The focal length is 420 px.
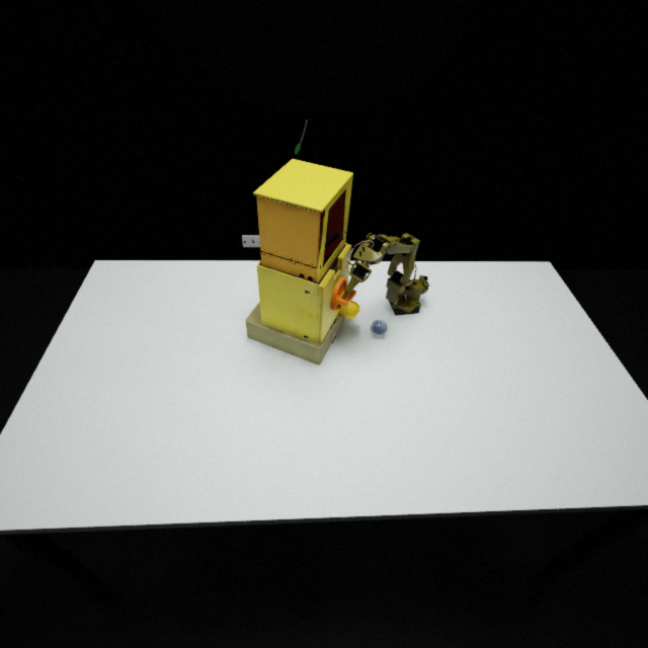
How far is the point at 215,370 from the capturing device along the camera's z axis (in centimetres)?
114.6

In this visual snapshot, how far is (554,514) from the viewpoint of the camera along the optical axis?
165.8cm

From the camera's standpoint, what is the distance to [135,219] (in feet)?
7.79

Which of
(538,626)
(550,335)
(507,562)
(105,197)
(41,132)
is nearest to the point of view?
(550,335)

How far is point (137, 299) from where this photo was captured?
1330 millimetres

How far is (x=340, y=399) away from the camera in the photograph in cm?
109.6

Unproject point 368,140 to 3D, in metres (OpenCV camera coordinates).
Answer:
(0.223, -0.929, 2.129)

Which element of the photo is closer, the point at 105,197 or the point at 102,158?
the point at 102,158

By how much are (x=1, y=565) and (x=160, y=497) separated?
1.05 metres

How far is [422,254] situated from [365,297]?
140.5 centimetres

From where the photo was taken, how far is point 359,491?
92.7cm

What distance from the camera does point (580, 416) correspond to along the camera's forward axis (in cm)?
109.2

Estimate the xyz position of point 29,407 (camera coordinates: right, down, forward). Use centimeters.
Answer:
(-72.5, 20.6, 103.9)

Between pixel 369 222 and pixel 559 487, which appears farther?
pixel 369 222

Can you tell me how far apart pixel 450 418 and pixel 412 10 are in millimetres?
1694

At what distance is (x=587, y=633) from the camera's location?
4.555ft

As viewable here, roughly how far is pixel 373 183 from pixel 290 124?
0.54 meters
